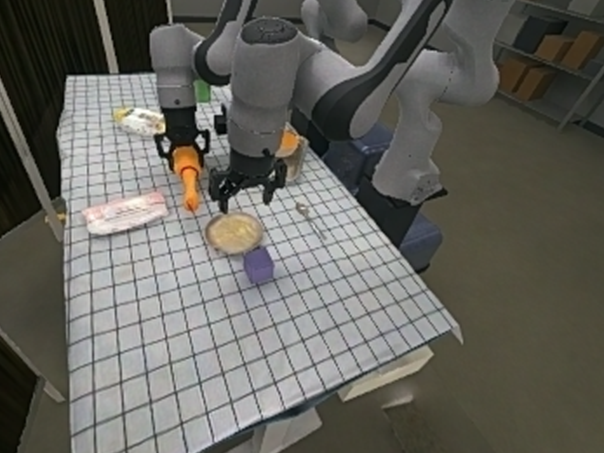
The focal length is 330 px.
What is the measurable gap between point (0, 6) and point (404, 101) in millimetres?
1243

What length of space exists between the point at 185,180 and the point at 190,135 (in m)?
0.119

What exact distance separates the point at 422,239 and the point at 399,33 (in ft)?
3.529

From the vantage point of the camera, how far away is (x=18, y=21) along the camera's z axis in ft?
3.207

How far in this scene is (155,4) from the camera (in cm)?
140.0

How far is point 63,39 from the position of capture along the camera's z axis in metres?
1.144

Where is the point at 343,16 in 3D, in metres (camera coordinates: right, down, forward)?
(0.137, -0.662, 0.944)

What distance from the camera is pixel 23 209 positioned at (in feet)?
4.231

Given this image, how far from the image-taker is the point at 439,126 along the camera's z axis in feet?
2.667

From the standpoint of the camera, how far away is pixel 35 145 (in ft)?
4.017

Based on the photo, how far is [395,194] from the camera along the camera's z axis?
36.95 inches

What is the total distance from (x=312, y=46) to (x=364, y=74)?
0.087m

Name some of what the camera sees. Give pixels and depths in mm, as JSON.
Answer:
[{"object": "orange rubber chicken", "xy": [190, 171], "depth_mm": 800}]

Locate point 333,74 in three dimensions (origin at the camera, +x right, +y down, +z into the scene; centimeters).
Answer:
(4.5, -20.7, 41.1)

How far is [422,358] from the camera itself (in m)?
1.265
